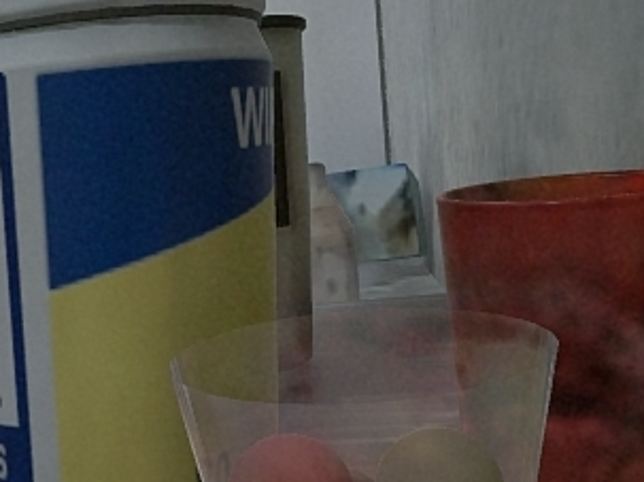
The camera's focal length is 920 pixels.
Estimate the camera's range to the clear cup seen at (417, 412). (Unit: cm) Tell me briefly.
Answer: The clear cup seen at (417, 412) sits about 17.8 cm away.
What distance is there between point (209, 35) and the clear cup seen at (417, 412) (cm)? Tell me briefly.
Answer: Somewhere around 14.0 cm.
Which one is less deep in the scene, point (362, 270) or point (209, 35)? Tell me briefly.
Answer: Pretty sure it's point (209, 35).
